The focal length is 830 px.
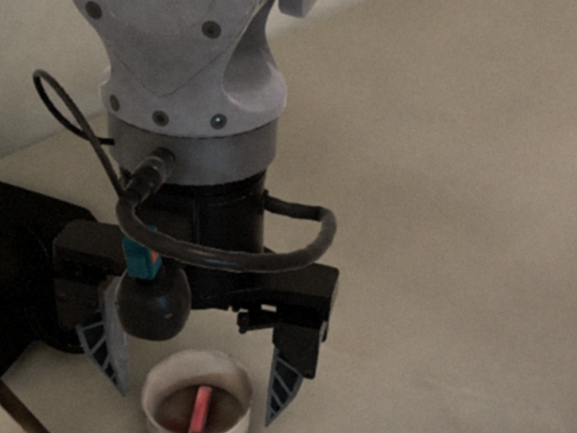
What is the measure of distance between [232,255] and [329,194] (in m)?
0.353

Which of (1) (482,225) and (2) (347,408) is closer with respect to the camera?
(2) (347,408)

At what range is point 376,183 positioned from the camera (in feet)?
2.151

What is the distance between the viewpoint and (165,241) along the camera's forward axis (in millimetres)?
292

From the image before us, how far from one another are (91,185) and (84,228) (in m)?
0.219

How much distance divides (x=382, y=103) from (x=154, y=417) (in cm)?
37.3

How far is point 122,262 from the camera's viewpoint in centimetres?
40.7

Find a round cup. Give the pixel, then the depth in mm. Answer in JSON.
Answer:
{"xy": [163, 400], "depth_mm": 494}

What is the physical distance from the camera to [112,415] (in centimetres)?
48.8

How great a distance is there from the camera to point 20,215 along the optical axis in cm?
59.1

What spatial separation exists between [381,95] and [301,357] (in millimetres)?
392

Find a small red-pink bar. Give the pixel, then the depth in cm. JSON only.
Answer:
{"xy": [202, 411], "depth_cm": 47.5}

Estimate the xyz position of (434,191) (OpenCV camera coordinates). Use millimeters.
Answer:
(115, -19, 650)

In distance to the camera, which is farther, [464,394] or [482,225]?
[482,225]

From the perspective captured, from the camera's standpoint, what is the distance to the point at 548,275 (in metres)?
0.584

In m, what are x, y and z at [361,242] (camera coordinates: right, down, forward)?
(0.053, 0.019, 0.604)

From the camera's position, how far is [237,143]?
1.152 ft

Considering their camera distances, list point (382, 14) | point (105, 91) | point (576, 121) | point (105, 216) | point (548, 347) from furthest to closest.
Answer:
1. point (382, 14)
2. point (576, 121)
3. point (105, 216)
4. point (548, 347)
5. point (105, 91)

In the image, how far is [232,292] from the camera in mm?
393
